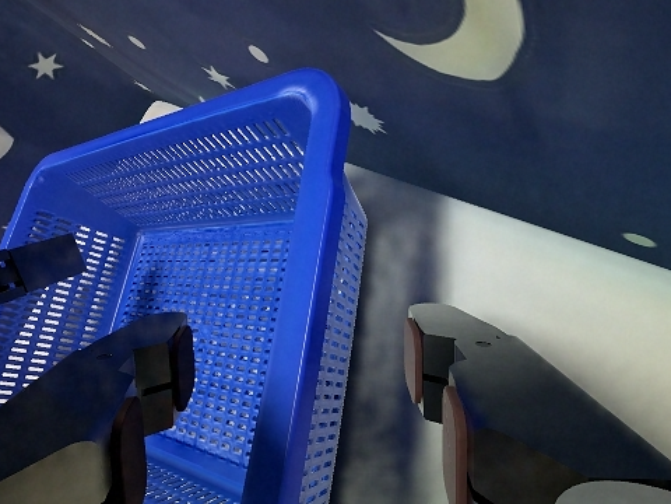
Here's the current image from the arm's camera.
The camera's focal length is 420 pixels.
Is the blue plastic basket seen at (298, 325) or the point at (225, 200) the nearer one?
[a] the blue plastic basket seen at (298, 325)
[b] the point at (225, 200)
[a]
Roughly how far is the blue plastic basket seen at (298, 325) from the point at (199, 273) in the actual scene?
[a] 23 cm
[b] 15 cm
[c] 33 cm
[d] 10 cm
[a]
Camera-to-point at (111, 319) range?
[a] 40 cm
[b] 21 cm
[a]
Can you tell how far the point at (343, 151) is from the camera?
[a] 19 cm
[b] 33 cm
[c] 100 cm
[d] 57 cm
[a]
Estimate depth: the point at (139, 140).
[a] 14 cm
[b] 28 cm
[b]
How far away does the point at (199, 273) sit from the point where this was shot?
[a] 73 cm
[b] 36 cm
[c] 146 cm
[b]
